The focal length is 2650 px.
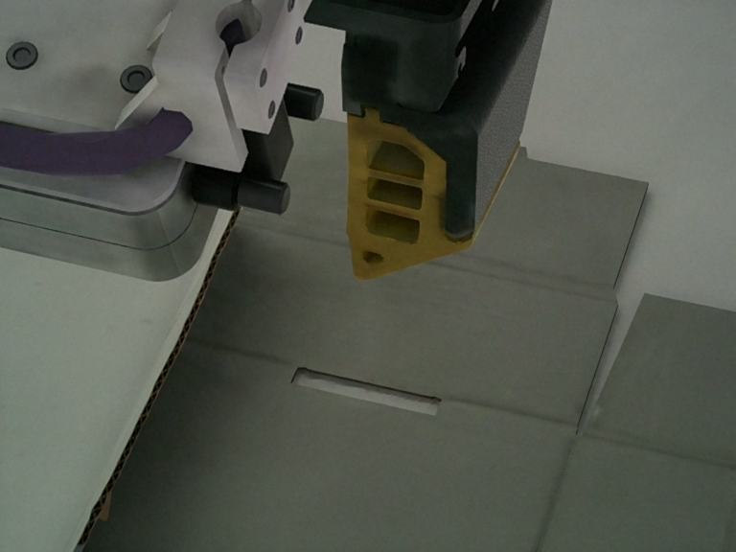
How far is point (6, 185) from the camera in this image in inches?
16.62

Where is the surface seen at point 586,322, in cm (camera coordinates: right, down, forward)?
(5.1, 1.1, 62.2)

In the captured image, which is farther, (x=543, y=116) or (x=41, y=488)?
(x=543, y=116)

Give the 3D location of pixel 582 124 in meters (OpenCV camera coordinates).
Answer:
(0.054, -0.039, 0.672)

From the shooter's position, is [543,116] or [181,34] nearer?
[181,34]

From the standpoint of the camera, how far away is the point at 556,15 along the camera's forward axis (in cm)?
70.2

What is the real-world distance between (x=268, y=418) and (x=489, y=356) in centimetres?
5.4

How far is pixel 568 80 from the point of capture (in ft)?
2.243

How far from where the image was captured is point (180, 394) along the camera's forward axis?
1.996 ft

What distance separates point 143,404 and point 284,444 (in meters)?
0.044

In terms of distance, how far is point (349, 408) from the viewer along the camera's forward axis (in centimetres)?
60.5

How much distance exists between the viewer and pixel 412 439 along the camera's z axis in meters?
0.598

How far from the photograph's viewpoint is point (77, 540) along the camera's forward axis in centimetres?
54.2

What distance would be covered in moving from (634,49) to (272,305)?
13.0 cm

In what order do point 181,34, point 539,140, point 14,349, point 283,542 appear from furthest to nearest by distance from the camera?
point 539,140
point 14,349
point 283,542
point 181,34

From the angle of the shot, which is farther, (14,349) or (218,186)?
(14,349)

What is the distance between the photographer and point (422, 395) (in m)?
0.608

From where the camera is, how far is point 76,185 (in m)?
0.419

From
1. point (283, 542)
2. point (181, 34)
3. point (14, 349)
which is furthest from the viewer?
point (14, 349)

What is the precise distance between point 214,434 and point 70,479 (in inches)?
1.33

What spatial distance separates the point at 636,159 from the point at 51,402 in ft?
0.528

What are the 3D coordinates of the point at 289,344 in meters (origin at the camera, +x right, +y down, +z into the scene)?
(-0.018, 0.016, 0.619)

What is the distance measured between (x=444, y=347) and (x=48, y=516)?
0.330ft
